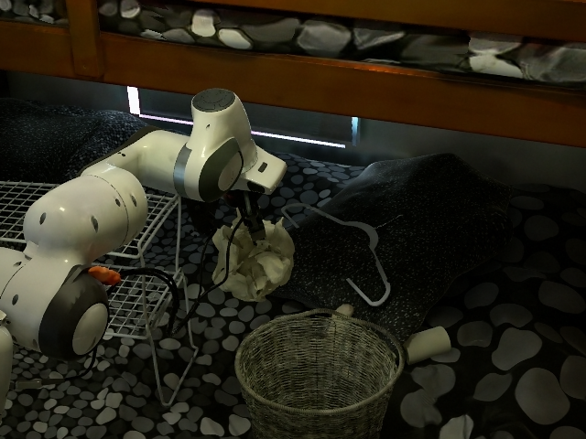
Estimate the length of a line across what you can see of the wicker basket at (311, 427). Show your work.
Real span ≈ 27.9 cm
Opposite edges: (236, 373), (400, 373)
Span in pixels = 400 - 236 = 164 px
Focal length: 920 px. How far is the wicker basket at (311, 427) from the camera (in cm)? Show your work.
Distance = focal length * real span / span in pixels = 920 * 27.9 / 164 = 156.5 cm
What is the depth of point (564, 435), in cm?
174.7
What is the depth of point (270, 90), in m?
1.588
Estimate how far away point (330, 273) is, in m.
2.045
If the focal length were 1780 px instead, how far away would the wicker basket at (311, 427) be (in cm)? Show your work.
Distance = focal length * real span / span in pixels = 1780 * 27.9 / 164 = 302.8 cm
